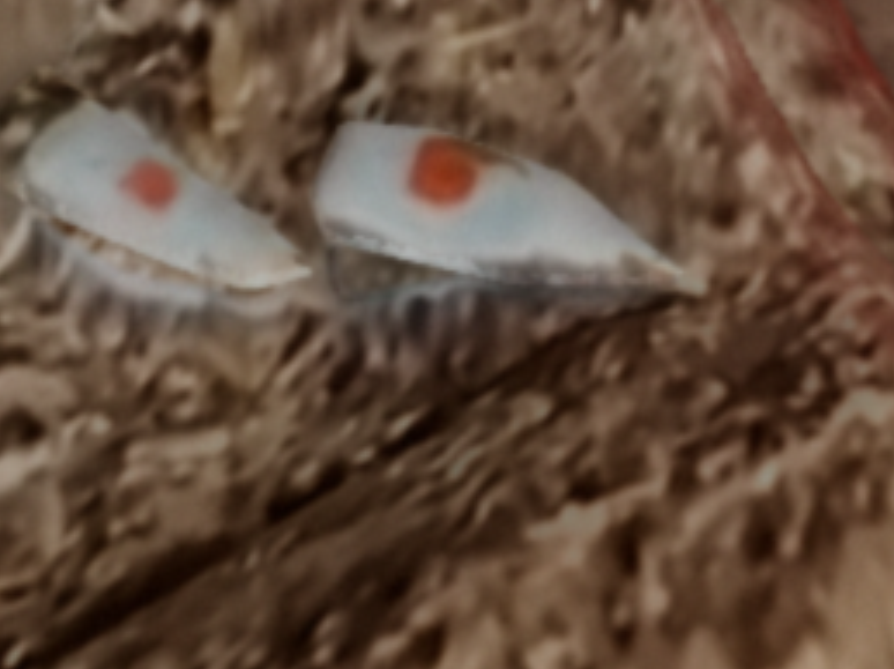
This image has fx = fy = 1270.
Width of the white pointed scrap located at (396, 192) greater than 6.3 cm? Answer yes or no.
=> no
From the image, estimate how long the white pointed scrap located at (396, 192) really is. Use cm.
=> 7.8 cm
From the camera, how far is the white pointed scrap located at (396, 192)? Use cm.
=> 28.3 cm
